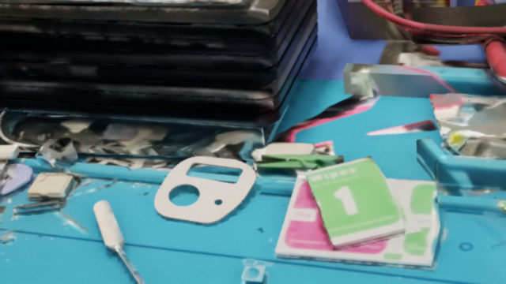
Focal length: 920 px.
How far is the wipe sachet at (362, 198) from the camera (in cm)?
31.5
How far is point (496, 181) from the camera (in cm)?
30.9
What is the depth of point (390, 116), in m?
0.356
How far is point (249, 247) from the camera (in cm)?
30.0
